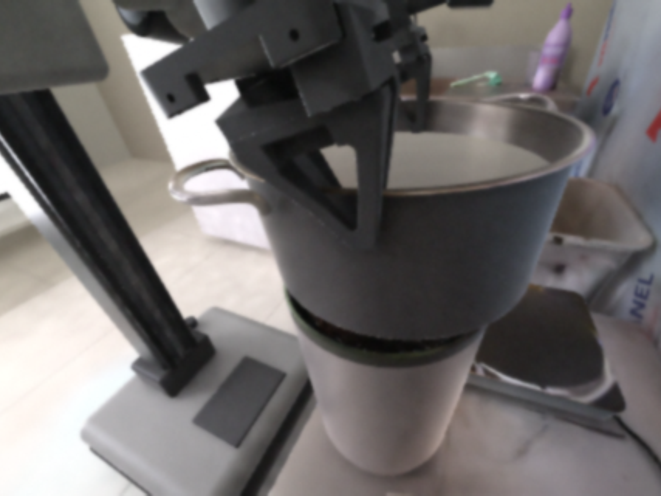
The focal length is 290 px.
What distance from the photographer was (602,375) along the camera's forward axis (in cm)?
45.9

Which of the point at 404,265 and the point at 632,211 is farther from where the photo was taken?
the point at 632,211

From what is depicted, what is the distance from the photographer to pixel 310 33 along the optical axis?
69 mm

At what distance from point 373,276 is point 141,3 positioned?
448 millimetres

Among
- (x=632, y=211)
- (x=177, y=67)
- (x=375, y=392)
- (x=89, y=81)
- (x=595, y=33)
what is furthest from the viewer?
(x=595, y=33)

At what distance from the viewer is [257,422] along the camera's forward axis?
72.7 cm

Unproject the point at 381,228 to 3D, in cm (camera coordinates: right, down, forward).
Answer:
(2.9, -1.1, 15.6)

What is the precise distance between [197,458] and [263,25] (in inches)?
33.70

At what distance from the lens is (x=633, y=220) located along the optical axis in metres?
0.67

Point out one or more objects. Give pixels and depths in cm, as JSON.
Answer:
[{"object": "large metal pot", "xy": [446, 188], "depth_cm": 13.2}]

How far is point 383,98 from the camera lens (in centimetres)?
9.6

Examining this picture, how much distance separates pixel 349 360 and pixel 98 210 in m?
0.58

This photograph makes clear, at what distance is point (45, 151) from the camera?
487 millimetres

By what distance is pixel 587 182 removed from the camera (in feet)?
2.85

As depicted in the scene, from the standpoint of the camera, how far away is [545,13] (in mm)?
1280

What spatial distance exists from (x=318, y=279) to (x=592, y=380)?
557 millimetres

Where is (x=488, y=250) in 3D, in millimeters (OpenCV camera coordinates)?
(94, 1, 162)

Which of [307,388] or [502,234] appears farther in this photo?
[307,388]
